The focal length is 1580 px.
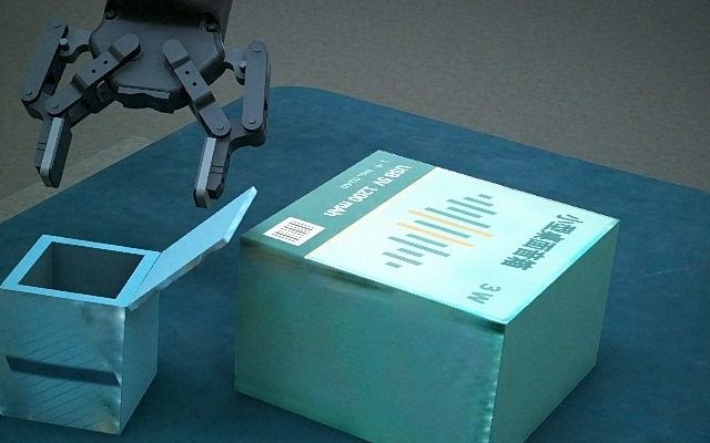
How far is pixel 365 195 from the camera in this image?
938 millimetres

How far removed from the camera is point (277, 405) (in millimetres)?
904

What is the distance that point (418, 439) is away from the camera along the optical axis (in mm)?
860

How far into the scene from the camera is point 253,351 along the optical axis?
0.899 meters

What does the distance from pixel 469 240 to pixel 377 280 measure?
7.8cm

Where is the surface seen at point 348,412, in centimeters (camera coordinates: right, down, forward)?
(-0.3, 10.6, 87.9)

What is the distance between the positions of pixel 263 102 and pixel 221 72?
0.044 metres

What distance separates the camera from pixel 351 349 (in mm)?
862

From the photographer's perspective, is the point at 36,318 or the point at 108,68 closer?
the point at 36,318

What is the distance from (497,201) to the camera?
946 millimetres

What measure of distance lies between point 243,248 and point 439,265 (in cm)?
10.9

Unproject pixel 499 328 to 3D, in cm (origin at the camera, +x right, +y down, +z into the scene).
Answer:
(7.4, 5.5, 80.8)

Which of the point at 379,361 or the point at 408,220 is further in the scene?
the point at 408,220

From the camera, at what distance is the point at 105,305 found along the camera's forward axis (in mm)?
835

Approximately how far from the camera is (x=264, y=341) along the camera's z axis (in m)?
0.892

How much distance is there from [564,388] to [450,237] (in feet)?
0.389

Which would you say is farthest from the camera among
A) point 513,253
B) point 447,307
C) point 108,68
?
point 108,68
